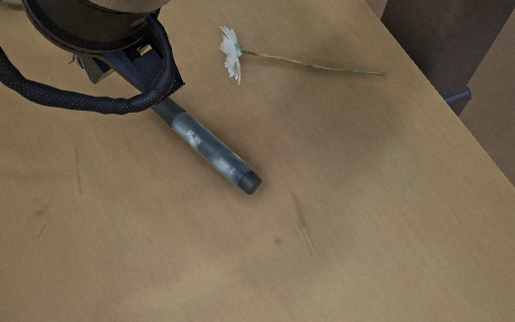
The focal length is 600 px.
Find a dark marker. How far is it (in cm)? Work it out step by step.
Location: (187, 126)
Edges: (175, 116), (258, 189)
Size in the image = sqrt((258 - 175)^2 + (189 - 116)^2) = 111 px
True size: about 10.1 cm
Depth = focal length * true size / size in the image = 600 * 10.1 / 111 = 54.6 cm
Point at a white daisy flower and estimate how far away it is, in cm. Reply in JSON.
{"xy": [233, 49], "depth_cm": 57.6}
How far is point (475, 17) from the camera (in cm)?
61.3
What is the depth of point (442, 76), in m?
0.695
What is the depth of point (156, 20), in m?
0.311
